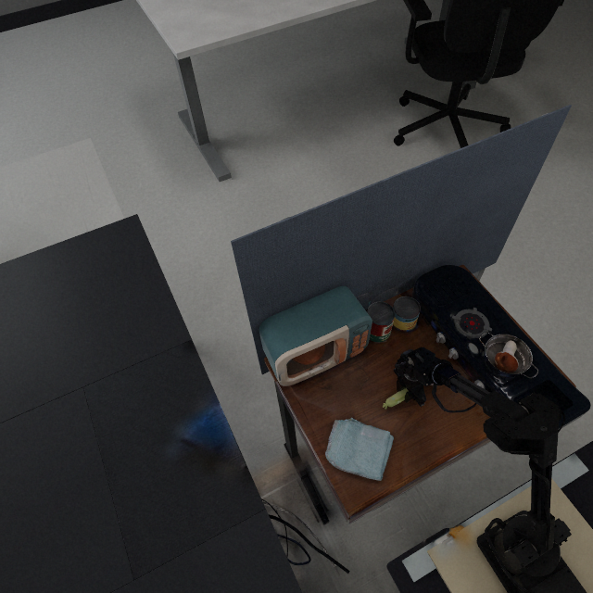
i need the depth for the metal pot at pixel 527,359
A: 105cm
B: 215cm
A
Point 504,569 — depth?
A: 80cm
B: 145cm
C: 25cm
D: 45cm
A
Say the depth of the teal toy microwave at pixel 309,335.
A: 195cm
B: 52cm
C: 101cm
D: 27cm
C
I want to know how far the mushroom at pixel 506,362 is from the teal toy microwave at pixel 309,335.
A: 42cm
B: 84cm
A
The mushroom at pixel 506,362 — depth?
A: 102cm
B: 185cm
A
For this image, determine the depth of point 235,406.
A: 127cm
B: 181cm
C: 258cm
B
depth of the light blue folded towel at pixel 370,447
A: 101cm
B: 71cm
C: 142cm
A
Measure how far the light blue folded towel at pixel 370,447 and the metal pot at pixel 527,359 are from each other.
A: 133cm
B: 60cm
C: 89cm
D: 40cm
D
